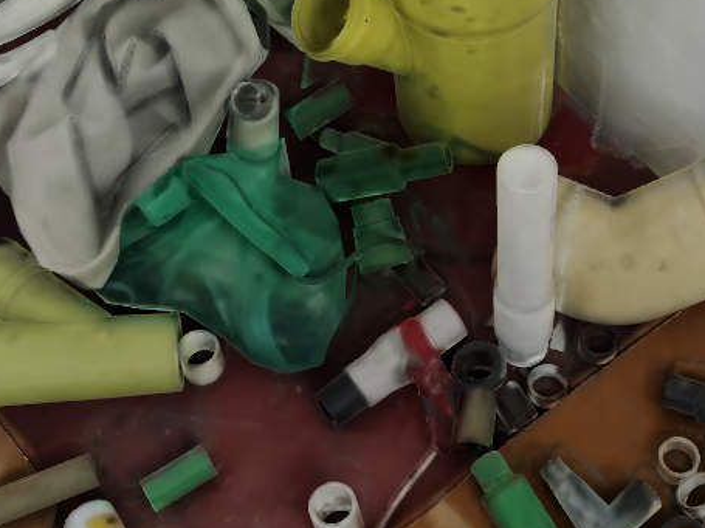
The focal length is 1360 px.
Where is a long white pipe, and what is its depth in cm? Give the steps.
Location: (526, 346)
Edge pixels: (497, 255), (552, 255)
Apparent span = 552 - 497 = 55 px
Physical span ≈ 3.1 cm
Depth = focal length × physical span / apparent span = 1360 × 3.1 / 55 = 76.7 cm
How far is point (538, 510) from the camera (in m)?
0.759
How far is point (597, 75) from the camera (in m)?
0.925
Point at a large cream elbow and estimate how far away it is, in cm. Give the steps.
Location: (612, 248)
Edge pixels: (644, 184), (662, 317)
Apparent span = √((662 - 644)² + (317 - 184)²) = 134 px
Physical span ≈ 8.2 cm
Depth = focal length × physical span / apparent span = 1360 × 8.2 / 134 = 83.2 cm
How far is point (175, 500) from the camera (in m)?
0.809
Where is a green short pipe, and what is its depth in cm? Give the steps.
Location: (178, 485)
Edge pixels: (147, 497), (210, 458)
Apparent span = √((210 - 147)² + (497 - 458)²) = 74 px
Physical span ≈ 4.2 cm
Depth = focal length × physical span / apparent span = 1360 × 4.2 / 74 = 77.2 cm
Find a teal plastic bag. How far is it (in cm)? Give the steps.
Location: (214, 259)
Edge pixels: (150, 184), (334, 331)
Apparent span = √((334 - 150)² + (331 - 184)²) = 236 px
Physical span ≈ 14.3 cm
Depth = focal length × physical span / apparent span = 1360 × 14.3 / 236 = 82.4 cm
